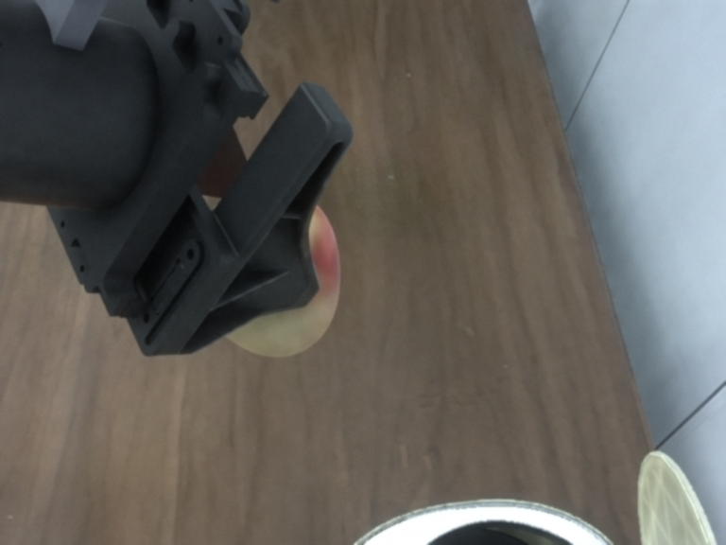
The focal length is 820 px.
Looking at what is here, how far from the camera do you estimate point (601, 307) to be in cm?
64.2

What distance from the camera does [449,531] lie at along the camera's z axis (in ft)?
1.217

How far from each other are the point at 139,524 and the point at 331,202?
0.290 meters

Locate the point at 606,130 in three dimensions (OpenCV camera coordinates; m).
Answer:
(0.257, -0.150, 0.868)

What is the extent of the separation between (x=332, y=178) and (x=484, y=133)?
156 mm

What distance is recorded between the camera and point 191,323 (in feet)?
0.844

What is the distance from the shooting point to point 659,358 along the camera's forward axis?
0.748 metres

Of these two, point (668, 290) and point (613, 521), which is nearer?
point (613, 521)

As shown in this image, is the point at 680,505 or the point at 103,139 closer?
the point at 103,139

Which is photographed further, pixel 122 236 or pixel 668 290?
pixel 668 290

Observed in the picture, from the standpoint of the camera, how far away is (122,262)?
24.8 centimetres

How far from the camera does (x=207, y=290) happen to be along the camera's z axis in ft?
0.812

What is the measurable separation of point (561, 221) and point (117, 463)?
1.312 ft

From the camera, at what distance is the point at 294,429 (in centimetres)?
53.6

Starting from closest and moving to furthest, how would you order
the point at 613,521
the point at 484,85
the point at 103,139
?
the point at 103,139 → the point at 613,521 → the point at 484,85

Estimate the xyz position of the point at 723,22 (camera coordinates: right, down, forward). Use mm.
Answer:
(294, -204, 671)

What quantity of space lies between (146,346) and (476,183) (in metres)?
0.479

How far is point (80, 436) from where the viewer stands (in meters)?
0.509

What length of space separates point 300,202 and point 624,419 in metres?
0.409

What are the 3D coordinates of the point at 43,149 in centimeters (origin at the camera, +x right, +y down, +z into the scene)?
(-8.2, -3.2, 21.2)

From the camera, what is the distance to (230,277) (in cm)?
24.8

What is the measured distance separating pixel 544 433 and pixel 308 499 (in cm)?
17.1

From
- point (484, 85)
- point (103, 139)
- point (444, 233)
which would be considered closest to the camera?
point (103, 139)
